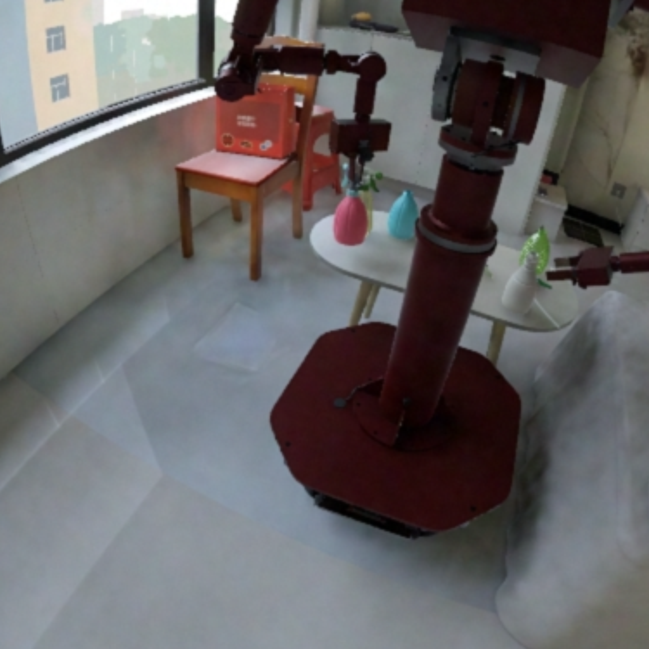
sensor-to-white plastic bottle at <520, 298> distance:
41 inches
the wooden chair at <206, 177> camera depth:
64 inches
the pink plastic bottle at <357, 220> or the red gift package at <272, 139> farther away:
the red gift package
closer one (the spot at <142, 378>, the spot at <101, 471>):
the spot at <101, 471>
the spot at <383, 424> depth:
39 inches
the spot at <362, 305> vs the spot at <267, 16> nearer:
the spot at <267, 16>
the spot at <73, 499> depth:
40 inches
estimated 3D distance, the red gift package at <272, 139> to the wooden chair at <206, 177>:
12 inches
